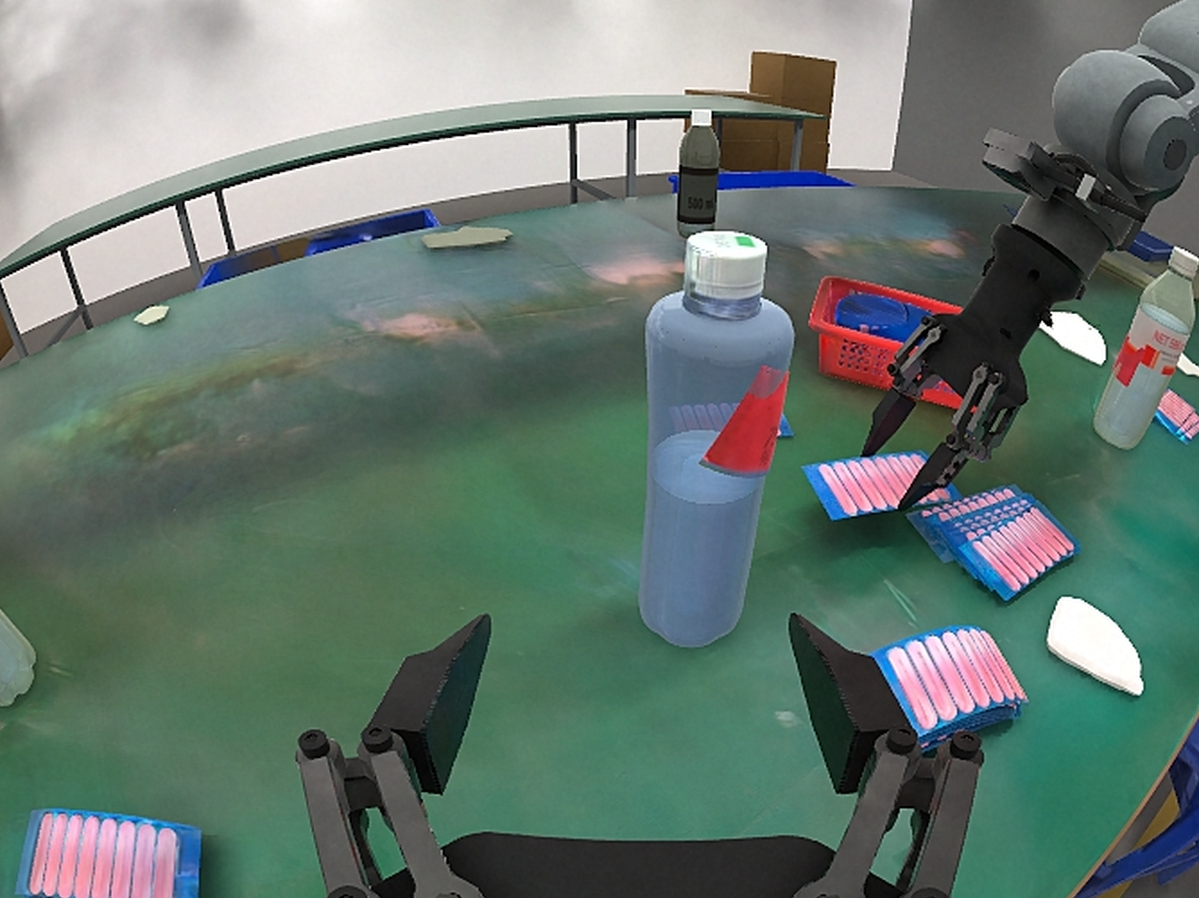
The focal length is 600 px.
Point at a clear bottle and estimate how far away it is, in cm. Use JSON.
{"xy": [1138, 359], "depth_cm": 45.5}
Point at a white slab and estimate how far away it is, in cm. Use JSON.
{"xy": [1092, 642], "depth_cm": 31.9}
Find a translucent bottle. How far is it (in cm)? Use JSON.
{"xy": [712, 449], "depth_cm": 24.6}
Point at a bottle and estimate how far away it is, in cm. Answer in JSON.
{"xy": [694, 144], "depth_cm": 82.8}
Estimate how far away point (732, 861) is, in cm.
7.8
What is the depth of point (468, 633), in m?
0.149
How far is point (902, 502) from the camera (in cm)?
38.2
